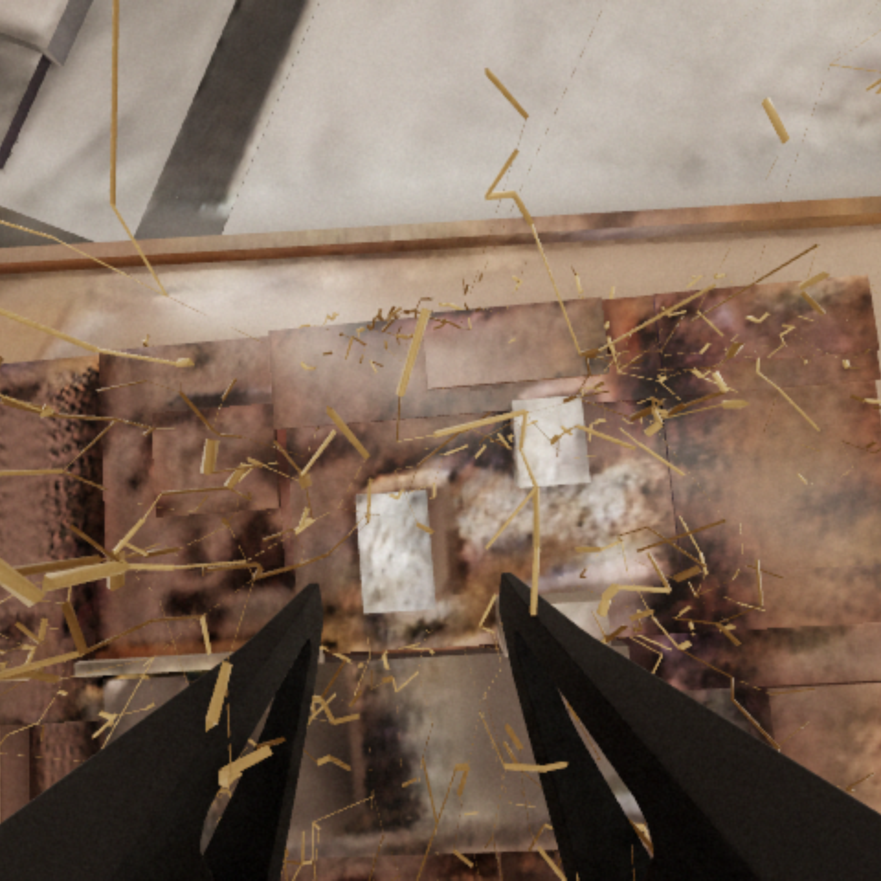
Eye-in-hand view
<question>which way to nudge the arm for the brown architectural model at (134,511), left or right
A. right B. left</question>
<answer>B</answer>
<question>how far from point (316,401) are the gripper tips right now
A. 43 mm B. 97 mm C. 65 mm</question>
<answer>B</answer>
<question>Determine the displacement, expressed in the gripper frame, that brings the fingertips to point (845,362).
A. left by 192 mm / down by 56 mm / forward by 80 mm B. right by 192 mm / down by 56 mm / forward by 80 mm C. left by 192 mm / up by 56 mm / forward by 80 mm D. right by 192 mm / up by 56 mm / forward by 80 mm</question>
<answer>D</answer>
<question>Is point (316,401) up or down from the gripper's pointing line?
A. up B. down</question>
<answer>A</answer>
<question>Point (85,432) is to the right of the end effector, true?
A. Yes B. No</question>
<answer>B</answer>
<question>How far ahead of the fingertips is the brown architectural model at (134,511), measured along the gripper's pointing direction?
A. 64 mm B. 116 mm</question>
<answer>A</answer>
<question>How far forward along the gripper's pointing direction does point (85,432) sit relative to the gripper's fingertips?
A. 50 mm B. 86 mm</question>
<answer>B</answer>
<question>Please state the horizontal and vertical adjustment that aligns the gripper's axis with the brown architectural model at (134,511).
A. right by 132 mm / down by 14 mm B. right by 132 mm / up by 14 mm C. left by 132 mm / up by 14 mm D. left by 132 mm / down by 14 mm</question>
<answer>D</answer>
